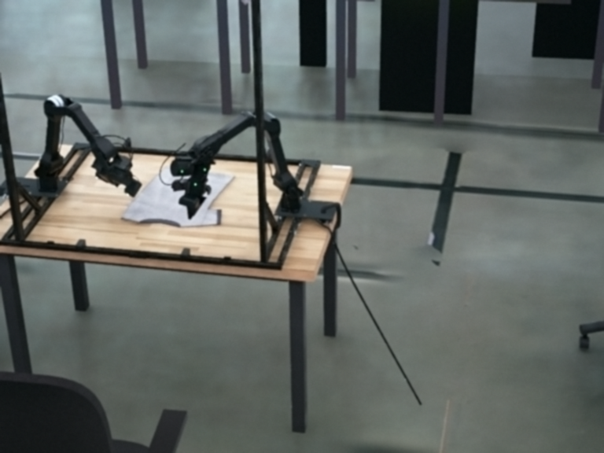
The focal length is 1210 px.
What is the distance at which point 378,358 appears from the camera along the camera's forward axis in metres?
4.851

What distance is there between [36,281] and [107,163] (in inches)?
52.40

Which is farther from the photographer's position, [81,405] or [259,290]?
[259,290]

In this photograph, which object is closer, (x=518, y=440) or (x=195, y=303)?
(x=518, y=440)

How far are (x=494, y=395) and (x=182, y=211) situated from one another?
54.74 inches

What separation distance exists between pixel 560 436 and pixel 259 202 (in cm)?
146.2

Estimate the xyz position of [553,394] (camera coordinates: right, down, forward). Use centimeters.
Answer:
(96.5, 64.5, 463.6)

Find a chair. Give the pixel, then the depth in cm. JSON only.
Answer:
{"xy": [582, 343], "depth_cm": 486.0}

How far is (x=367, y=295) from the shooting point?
17.217 ft

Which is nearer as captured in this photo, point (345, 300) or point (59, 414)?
point (59, 414)

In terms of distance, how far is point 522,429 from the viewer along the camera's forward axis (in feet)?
14.640

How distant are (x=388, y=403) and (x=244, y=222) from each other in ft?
3.011

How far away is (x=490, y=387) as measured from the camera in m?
4.679

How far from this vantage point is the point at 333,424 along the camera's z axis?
4.499 metres

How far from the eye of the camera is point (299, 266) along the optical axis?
13.307 ft

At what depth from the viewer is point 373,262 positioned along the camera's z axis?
5.482 meters

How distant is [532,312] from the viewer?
5.117m

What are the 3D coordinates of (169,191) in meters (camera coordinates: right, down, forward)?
(-0.495, -0.131, 4.512)
